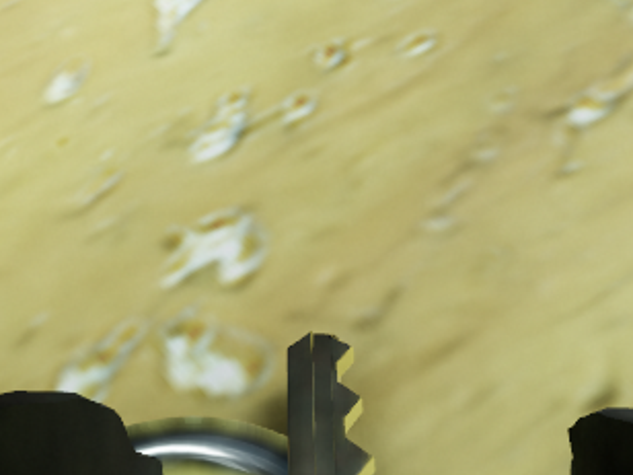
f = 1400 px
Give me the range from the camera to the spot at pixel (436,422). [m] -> Roughly 0.099 m.
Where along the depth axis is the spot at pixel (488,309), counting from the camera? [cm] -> That's 10.5 cm.
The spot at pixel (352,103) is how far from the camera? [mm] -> It's roughly 125 mm from the lens.
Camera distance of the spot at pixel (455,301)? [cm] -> It's about 10.7 cm away.
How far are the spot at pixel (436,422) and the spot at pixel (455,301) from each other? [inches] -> The distance is about 0.4 in.
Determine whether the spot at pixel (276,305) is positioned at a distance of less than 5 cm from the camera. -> no
